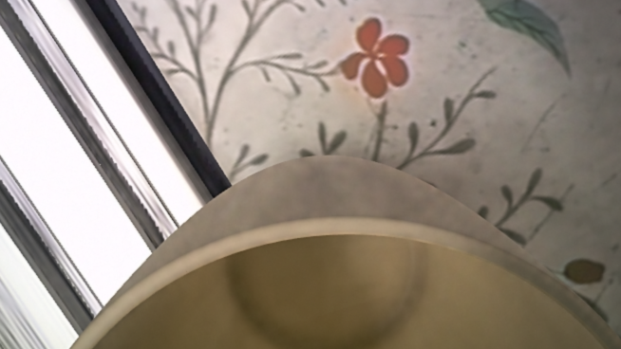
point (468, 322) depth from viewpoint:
15.0 centimetres
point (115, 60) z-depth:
17.4 centimetres
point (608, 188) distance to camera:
17.9 centimetres
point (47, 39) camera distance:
17.8 centimetres
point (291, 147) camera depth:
17.6 centimetres
